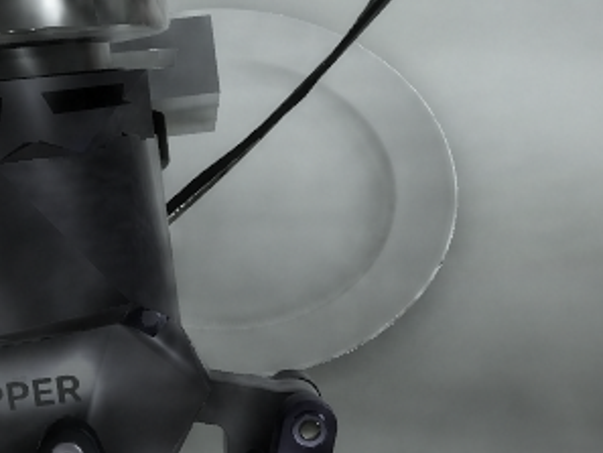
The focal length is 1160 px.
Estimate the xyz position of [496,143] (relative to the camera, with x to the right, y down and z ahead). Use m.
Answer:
(0.084, -0.036, 0.512)

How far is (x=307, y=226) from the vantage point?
1.546 ft

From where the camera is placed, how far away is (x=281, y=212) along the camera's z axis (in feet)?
1.557

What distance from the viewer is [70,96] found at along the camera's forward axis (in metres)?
0.202

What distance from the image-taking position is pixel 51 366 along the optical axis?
8.90 inches

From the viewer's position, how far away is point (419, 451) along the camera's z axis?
0.421 meters

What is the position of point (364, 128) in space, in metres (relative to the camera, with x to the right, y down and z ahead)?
(0.027, -0.042, 0.497)

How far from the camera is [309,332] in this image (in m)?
0.429

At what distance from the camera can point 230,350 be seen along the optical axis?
1.382ft

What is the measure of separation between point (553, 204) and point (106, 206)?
0.316 m

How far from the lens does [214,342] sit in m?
0.424

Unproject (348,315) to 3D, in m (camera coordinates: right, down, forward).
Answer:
(0.017, 0.033, 0.434)

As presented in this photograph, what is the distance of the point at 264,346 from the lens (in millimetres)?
424
